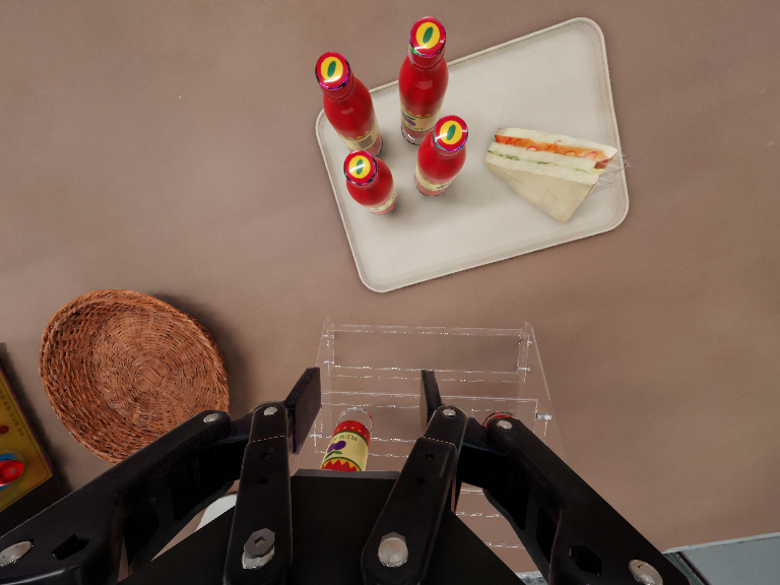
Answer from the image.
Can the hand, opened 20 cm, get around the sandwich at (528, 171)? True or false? True
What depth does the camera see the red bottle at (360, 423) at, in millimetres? Roughly 375 mm
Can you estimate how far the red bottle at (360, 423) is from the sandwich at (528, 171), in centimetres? Roughly 36.7 cm
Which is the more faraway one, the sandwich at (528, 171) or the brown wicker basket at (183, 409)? The brown wicker basket
